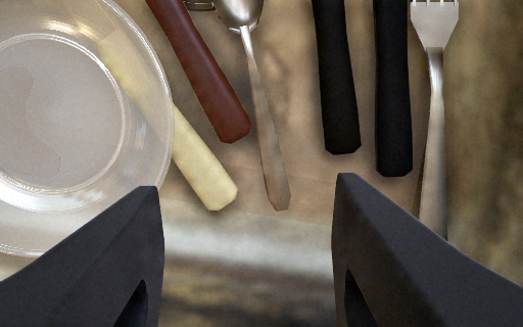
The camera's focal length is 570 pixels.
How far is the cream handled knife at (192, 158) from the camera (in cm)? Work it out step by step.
Real size: about 1.6 cm
Edges: (179, 168), (208, 148)
Size in the image = sqrt((208 - 179)^2 + (168 - 148)^2) = 35 px
Depth = focal length * real size / size in the image = 570 * 1.6 / 35 = 26.1 cm
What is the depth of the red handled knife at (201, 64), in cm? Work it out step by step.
Real size: about 1.5 cm
Edges: (185, 74), (214, 57)
Size in the image = sqrt((214 - 185)^2 + (74 - 57)^2) = 34 px
Depth = focal length * real size / size in the image = 570 * 1.5 / 34 = 25.1 cm
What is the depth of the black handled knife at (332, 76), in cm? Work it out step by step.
Real size: about 1.5 cm
Edges: (318, 78), (352, 74)
Size in the image = sqrt((352 - 318)^2 + (78 - 74)^2) = 34 px
Depth = focal length * real size / size in the image = 570 * 1.5 / 34 = 25.1 cm
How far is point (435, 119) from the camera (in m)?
0.260
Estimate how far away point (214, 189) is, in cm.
26.4
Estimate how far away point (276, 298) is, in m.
0.261
